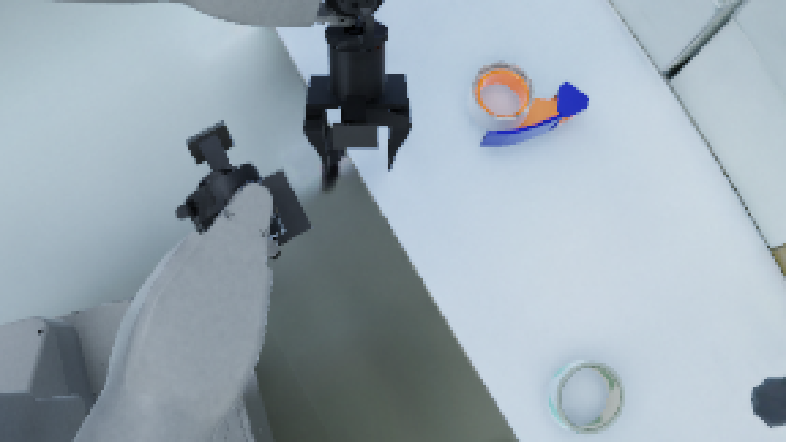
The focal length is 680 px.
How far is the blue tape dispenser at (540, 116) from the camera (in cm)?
90.9
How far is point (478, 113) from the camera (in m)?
0.873
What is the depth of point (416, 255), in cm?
86.2
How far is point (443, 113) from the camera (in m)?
0.908
